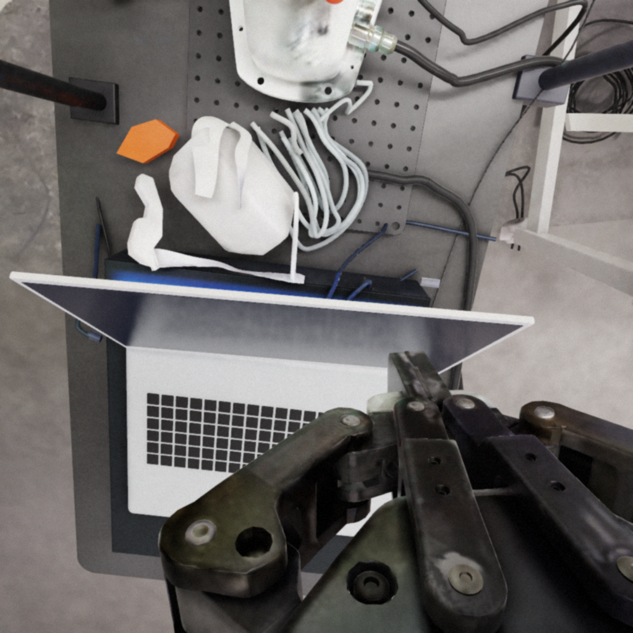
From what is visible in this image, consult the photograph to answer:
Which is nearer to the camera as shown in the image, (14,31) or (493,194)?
(493,194)

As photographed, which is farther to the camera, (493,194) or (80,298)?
(493,194)

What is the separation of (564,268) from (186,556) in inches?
67.21

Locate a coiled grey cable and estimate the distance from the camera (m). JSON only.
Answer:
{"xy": [303, 170], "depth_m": 0.602}

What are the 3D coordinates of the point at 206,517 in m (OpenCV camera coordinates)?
(-0.021, 0.038, 0.088)

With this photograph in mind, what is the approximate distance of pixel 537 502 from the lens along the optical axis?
0.084 m

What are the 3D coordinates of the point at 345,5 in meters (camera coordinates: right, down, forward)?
(0.029, -0.302, 0.454)

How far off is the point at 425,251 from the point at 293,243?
0.722ft

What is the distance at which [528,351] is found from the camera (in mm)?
1648

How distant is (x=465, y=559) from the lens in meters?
0.072

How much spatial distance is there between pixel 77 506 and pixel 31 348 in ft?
3.412

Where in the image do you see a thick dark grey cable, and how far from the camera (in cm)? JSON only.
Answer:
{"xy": [549, 59], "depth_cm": 57.3}

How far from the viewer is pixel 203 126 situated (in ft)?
1.756

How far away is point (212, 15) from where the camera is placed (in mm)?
568

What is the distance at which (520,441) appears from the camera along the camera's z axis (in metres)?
0.101

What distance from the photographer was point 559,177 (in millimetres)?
1456

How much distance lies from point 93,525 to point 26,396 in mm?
1105

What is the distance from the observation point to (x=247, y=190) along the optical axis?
0.540 meters

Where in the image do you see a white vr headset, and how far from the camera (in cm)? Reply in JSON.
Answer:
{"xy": [235, 178], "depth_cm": 53.4}

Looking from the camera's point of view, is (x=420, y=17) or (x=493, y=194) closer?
(x=420, y=17)
